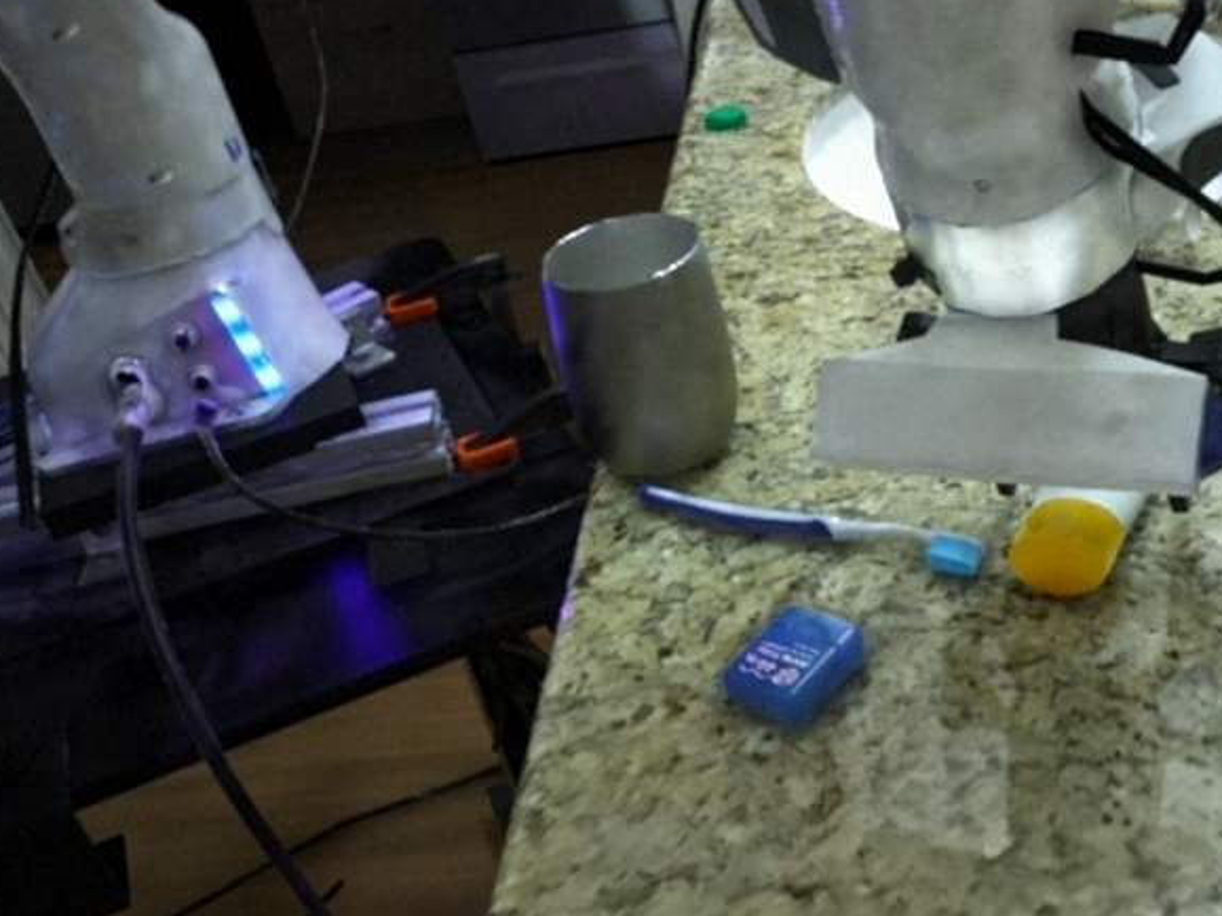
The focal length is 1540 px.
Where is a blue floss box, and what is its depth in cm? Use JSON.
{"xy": [813, 655], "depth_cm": 62.5}
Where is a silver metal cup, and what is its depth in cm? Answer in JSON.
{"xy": [629, 412], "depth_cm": 74.7}
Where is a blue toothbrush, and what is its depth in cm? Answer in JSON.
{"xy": [942, 554], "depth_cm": 67.4}
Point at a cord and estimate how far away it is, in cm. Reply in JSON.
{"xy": [361, 532], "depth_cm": 91.6}
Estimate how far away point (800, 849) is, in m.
0.568
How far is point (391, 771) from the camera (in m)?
1.903
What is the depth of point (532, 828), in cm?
59.9
